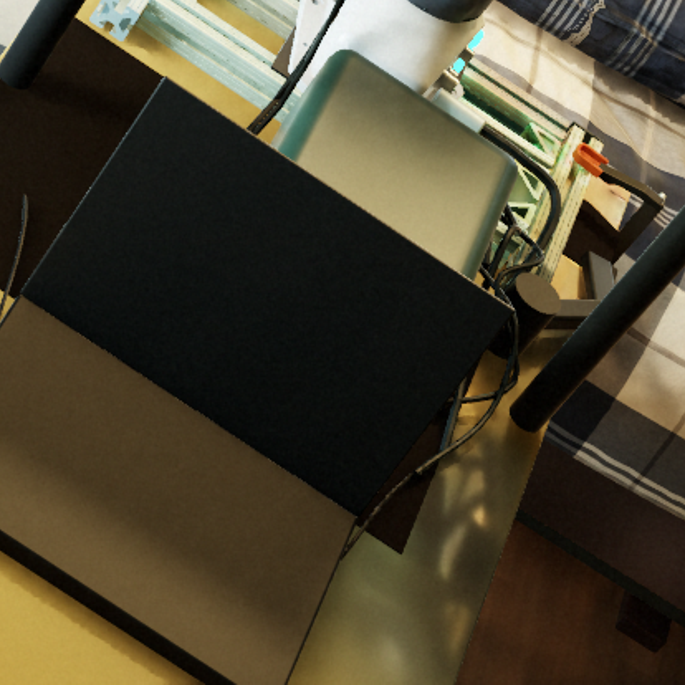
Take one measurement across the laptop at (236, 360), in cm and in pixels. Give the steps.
True size ~ 39.3 cm
Edges: (79, 602), (344, 195)
Size in pixels = sqrt((344 - 79)**2 + (602 - 195)**2) = 486 px
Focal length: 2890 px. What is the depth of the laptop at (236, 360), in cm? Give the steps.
Depth = focal length * true size / size in pixels = 2890 * 39.3 / 486 = 233.7 cm
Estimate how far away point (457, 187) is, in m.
2.611
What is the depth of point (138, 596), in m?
2.228
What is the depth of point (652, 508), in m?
3.248
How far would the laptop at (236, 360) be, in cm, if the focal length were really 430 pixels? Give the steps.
Depth = focal length * true size / size in pixels = 430 * 39.3 / 486 = 34.8 cm
